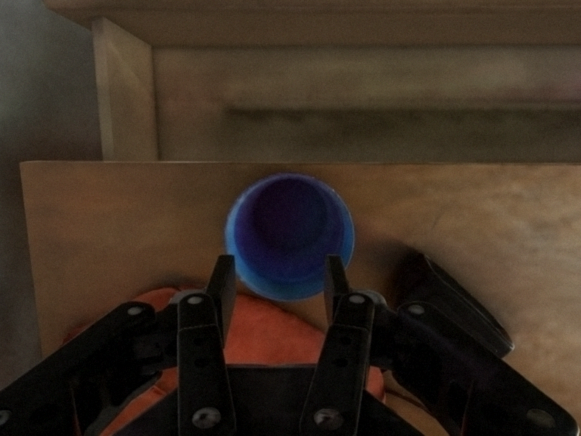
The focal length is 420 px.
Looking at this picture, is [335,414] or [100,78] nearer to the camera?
[335,414]

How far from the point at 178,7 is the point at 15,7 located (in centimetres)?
17.0

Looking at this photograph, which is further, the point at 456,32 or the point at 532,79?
the point at 532,79

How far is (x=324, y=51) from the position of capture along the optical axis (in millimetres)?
535

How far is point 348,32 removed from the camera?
0.46 metres

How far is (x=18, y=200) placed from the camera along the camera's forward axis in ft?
1.37

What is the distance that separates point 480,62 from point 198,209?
1.353ft

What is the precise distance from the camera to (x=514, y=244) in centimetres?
34.9

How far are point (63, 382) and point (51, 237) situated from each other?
0.29 m

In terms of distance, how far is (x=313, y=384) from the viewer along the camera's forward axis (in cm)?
9.9

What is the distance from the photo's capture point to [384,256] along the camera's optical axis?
1.157 feet

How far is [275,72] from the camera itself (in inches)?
21.27

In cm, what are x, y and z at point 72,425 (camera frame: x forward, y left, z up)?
(9.6, 5.0, -4.7)

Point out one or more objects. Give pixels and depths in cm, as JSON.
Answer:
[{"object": "blue cup", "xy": [289, 258], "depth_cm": 31.2}]

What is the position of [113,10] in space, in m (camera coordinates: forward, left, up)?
(0.385, 0.161, 0.188)

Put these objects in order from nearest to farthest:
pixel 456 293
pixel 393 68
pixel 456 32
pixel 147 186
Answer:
pixel 456 293
pixel 147 186
pixel 456 32
pixel 393 68

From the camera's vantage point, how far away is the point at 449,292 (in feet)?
1.03

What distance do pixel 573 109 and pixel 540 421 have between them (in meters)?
0.58
